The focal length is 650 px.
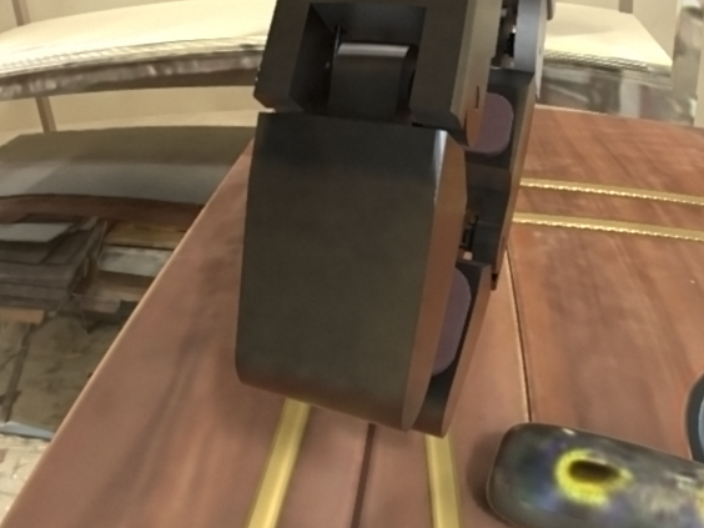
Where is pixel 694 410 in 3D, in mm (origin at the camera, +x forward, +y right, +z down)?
(212, 126, 46)

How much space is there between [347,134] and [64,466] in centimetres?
15.2

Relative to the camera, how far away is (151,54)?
1512 millimetres

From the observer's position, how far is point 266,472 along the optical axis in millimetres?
188

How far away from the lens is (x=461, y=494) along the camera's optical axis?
0.182 metres

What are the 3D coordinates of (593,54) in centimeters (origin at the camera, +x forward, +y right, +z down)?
(138.4, 55.6, -48.5)

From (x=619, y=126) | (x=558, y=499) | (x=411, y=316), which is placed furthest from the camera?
(x=619, y=126)

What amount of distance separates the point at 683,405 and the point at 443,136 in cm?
16.9

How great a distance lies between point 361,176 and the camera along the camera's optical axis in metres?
0.105

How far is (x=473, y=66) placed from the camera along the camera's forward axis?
0.107 m

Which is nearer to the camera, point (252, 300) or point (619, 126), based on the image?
point (252, 300)

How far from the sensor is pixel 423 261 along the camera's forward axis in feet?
0.339

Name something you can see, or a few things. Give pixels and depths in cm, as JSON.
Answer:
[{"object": "metal file", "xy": [564, 482], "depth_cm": 16.0}, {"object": "outer short gold strip", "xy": [616, 191], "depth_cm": 36.8}]

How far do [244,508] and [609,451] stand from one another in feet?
0.349

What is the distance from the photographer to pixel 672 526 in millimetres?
147

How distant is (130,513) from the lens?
17.4cm

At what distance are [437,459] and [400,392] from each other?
0.094 m

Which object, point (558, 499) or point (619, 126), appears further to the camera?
point (619, 126)
